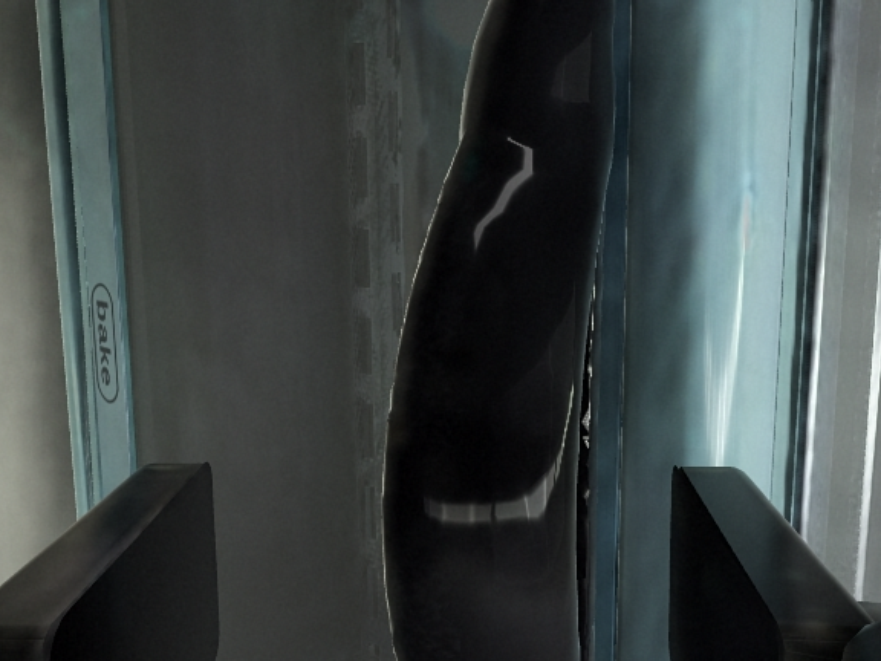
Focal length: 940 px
(1) hmm, point column 741, row 378... left of my hand or right?
Solution: Right.
(2) Relative to the gripper, how far over to the left or right is point column 822, row 317, in cm? No need to be exact. Say it as you would aloud.
Solution: Five centimetres to the right.
(3) to reach point column 545, row 63 do the jaws go right?
Solution: Yes.
